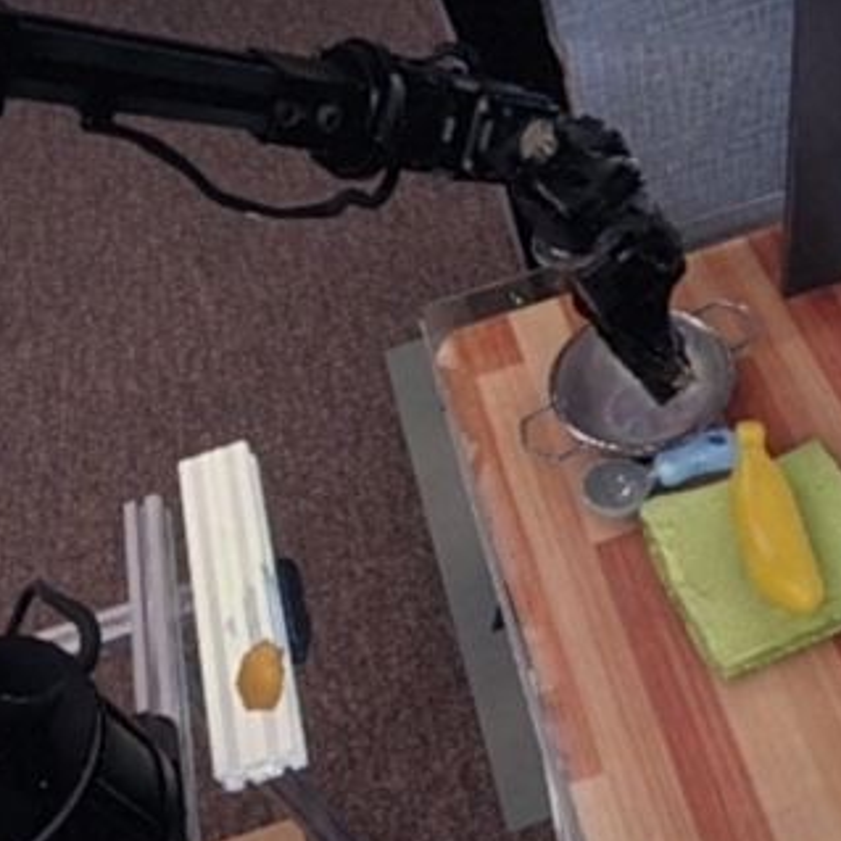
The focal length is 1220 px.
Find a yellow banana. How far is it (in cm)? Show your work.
Position in the image: (784, 586)
Edge pixels: (735, 435), (797, 613)
Apparent size = sqrt((797 - 735)^2 + (613 - 435)^2) = 188 px
Real size: about 8.9 cm
Distance from the camera = focal length * real size / apparent size = 1220 * 8.9 / 188 = 57.8 cm
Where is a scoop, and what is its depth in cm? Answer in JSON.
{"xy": [620, 491], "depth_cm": 62.4}
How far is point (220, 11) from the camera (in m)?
1.968
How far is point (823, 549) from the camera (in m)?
0.577
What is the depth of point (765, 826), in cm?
51.1
